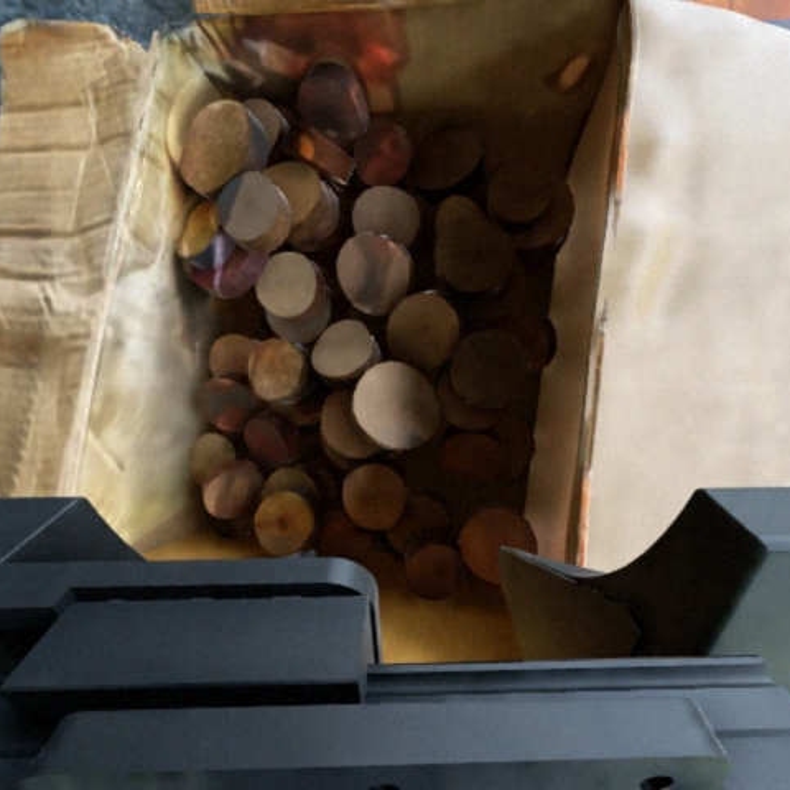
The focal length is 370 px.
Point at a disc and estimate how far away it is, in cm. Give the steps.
Position in the image: (385, 501)
Edges: (342, 492), (408, 492)
Size in pixels = 408 - 342 = 66 px
Real size: about 5.2 cm
Distance = focal length * real size / size in pixels = 370 * 5.2 / 66 = 29.2 cm
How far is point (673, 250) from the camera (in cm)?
21.2
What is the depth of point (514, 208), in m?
0.289
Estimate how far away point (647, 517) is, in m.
0.205
